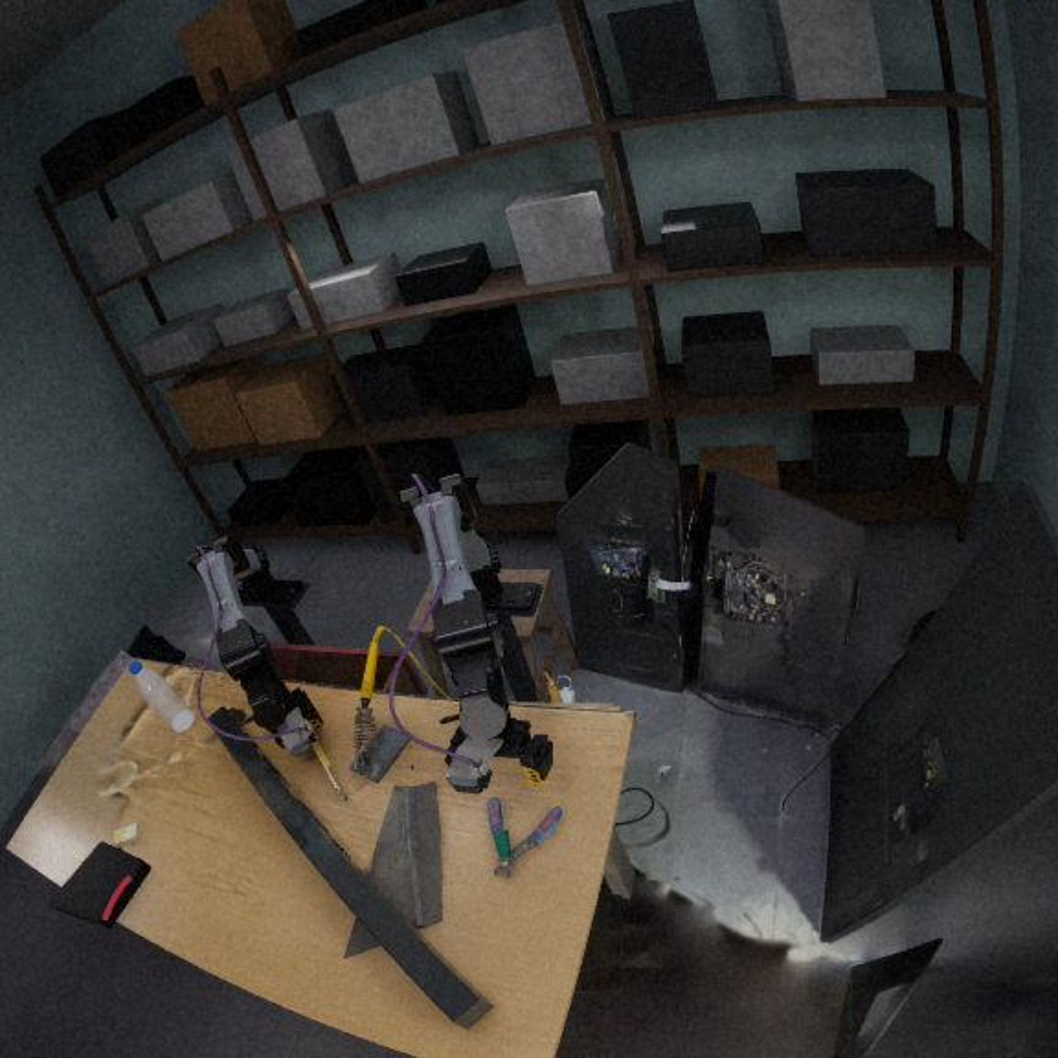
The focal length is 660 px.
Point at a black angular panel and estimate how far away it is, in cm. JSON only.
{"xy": [630, 629], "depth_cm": 195.8}
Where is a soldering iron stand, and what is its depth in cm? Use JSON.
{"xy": [390, 737], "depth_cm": 115.1}
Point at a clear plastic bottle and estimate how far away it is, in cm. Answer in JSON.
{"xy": [179, 711], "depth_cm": 129.4}
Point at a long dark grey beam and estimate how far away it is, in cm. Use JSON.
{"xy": [417, 952], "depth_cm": 75.6}
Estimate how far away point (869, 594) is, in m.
1.983
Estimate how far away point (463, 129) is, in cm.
187.6
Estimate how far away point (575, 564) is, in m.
1.928
